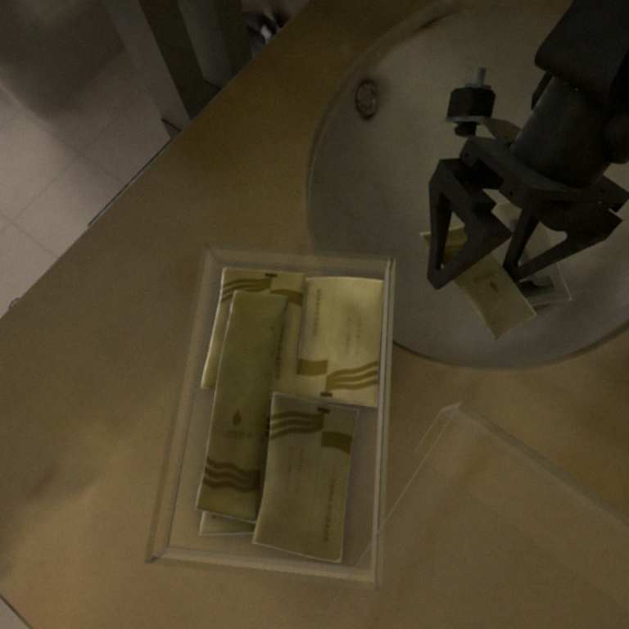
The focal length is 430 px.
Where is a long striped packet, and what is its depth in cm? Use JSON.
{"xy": [242, 354], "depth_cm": 31.9}
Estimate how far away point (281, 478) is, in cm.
29.6
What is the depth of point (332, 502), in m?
0.30
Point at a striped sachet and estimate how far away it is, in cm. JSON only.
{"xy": [485, 278], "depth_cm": 33.3}
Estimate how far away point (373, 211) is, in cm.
51.2
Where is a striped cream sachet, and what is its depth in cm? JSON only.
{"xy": [347, 358], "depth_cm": 32.8}
